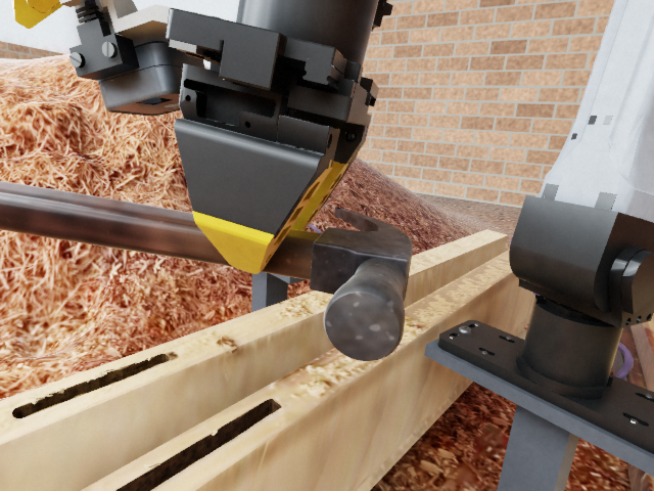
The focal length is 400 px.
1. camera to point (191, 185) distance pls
158 mm.
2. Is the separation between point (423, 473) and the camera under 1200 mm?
Yep.
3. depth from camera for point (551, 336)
304 mm.
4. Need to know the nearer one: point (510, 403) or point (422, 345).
Point (422, 345).
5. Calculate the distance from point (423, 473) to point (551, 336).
280 mm.
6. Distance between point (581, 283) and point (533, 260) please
37 mm.
